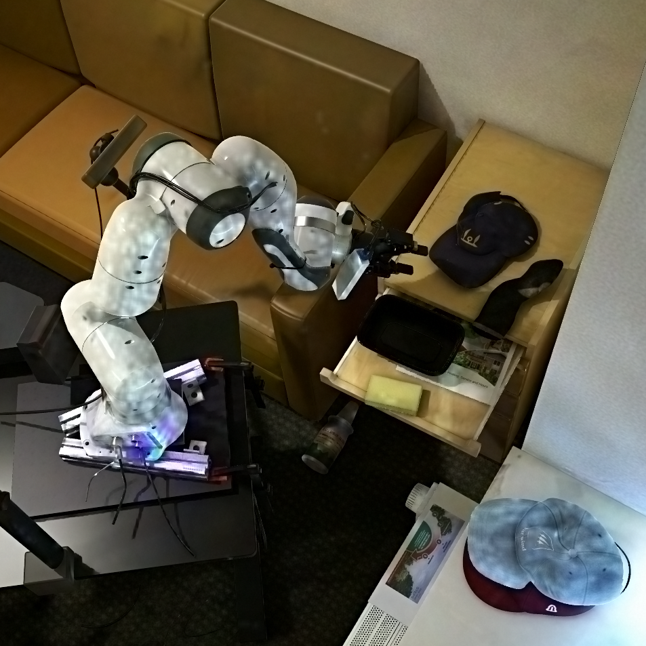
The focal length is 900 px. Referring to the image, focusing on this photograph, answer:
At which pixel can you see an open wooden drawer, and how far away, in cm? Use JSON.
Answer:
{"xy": [468, 417], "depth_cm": 195.3}

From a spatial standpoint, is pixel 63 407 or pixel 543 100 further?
pixel 543 100

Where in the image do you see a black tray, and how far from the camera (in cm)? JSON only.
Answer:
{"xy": [408, 346], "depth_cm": 204.4}

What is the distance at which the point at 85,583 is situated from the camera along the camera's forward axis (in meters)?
2.530

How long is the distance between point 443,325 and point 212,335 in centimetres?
52.4

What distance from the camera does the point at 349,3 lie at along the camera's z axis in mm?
2277

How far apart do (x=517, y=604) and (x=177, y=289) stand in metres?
1.304

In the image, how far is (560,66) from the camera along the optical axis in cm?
205.2

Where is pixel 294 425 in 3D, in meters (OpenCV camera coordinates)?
(-0.086, 0.310, 2.732)

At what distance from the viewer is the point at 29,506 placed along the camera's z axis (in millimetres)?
1847

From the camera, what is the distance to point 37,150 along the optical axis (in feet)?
9.167

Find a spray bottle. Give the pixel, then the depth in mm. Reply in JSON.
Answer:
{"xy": [339, 432], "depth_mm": 2630}

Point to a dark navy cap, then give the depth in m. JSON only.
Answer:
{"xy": [477, 230], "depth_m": 2.078}

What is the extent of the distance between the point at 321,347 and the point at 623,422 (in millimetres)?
945

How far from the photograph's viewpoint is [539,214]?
217.1cm

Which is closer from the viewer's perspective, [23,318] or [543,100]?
[23,318]

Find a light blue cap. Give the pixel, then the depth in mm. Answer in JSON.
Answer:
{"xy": [554, 527], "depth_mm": 1625}

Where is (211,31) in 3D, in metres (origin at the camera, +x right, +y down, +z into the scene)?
(-0.304, -0.792, 2.449)

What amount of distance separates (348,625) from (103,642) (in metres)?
0.666

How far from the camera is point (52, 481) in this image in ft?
6.141

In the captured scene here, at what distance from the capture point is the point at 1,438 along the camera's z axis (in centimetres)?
195.3

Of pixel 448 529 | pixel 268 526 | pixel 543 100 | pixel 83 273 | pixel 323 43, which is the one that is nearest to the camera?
pixel 448 529
